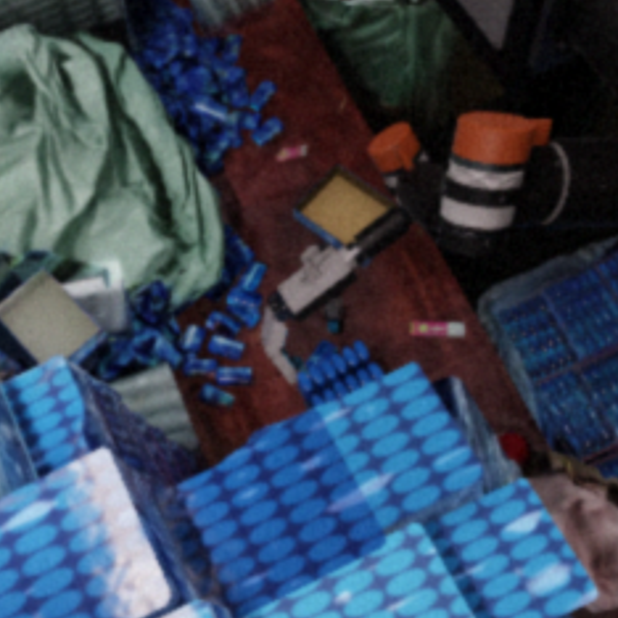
| camera range to point (x=540, y=191) | 0.91 m. |
| farther target (point (x=202, y=524), point (x=204, y=91)) | Point (x=204, y=91). |
| extra depth of point (x=402, y=19) over point (x=117, y=344) | 0.65 m. |
| camera range to point (x=463, y=532) | 0.66 m. |
| point (x=175, y=405) camera depth | 1.21 m. |
| 3D dist point (x=117, y=344) to point (x=463, y=532) | 0.77 m. |
